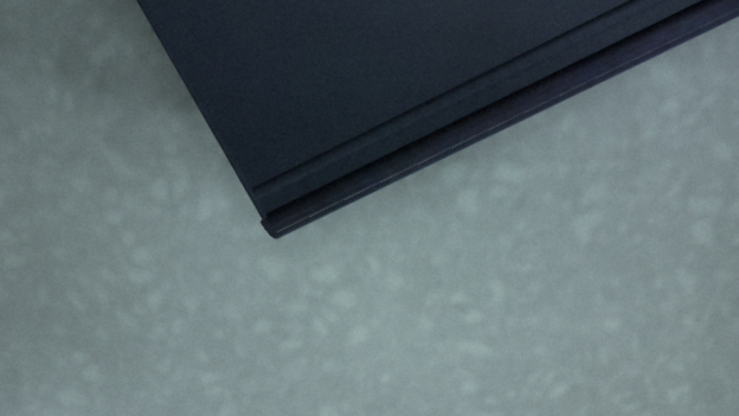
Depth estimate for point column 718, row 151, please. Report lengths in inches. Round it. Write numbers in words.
six inches

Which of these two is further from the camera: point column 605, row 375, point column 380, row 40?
point column 605, row 375

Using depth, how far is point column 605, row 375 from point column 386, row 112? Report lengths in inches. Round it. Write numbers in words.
three inches

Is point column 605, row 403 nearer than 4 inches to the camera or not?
no

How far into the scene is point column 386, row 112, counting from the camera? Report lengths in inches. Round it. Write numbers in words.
four inches

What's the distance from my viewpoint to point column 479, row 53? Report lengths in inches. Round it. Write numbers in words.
four inches

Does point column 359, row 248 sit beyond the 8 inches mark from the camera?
no

